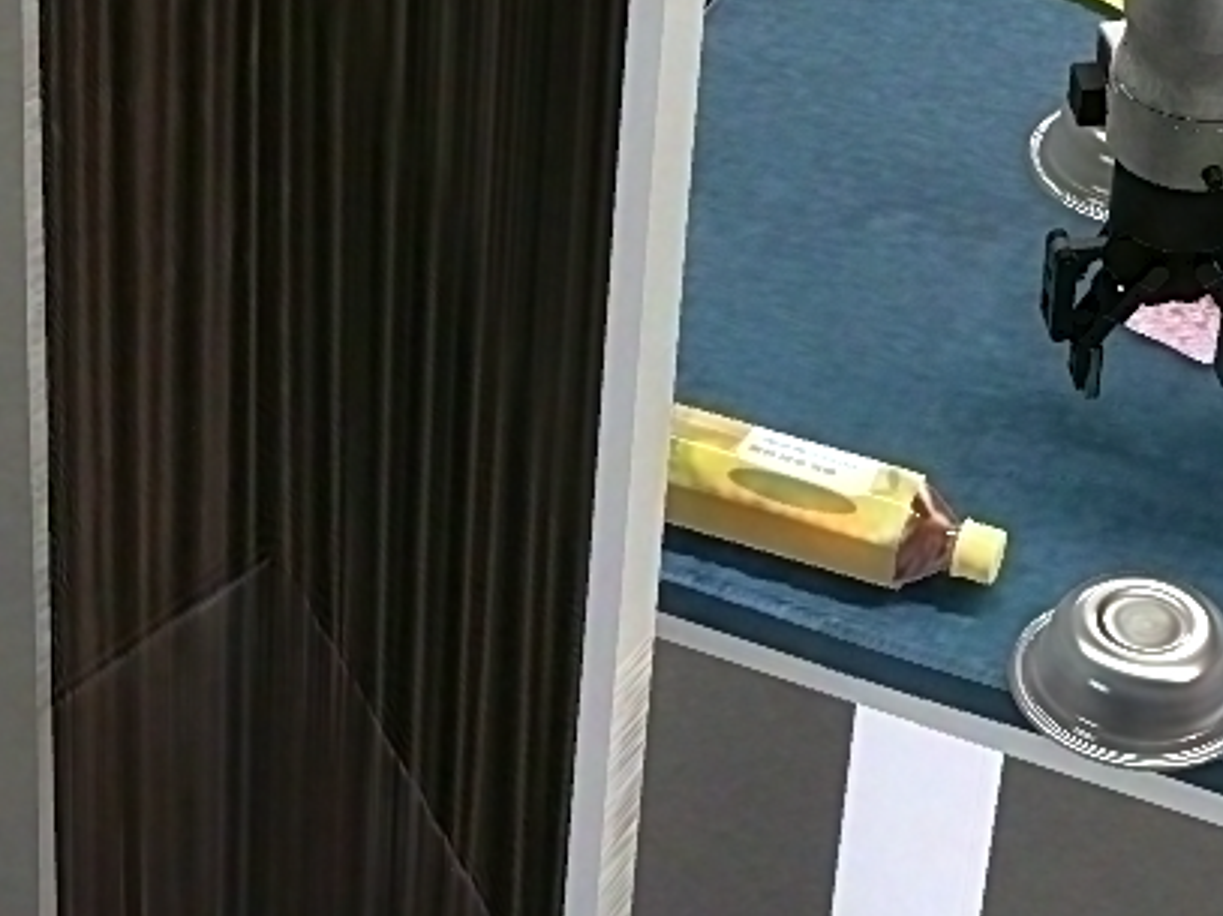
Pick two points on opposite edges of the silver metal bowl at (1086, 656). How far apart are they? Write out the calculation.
True size ≈ 11.3 cm
Edges: (1070, 593), (1198, 765)
Size in pixels = √((1198 − 1070)² + (765 − 593)²) = 214 px
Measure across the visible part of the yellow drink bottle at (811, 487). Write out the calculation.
True size ≈ 6.2 cm
Edges: (791, 558), (823, 448)
Size in pixels = √((823 − 791)² + (558 − 448)²) = 115 px
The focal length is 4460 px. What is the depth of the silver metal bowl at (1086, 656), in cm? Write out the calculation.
Distance from the camera = focal length × true size / size in pixels = 4460 × 11.3 / 214 = 235.5 cm
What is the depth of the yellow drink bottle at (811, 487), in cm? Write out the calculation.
Distance from the camera = focal length × true size / size in pixels = 4460 × 6.2 / 115 = 240.5 cm
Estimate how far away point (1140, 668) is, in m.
2.311
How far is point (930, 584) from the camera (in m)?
2.416
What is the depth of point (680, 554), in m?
2.419
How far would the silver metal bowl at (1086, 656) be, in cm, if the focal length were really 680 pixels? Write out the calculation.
Distance from the camera = focal length × true size / size in pixels = 680 × 11.3 / 214 = 35.9 cm
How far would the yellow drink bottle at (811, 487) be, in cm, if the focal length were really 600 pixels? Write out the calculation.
Distance from the camera = focal length × true size / size in pixels = 600 × 6.2 / 115 = 32.3 cm
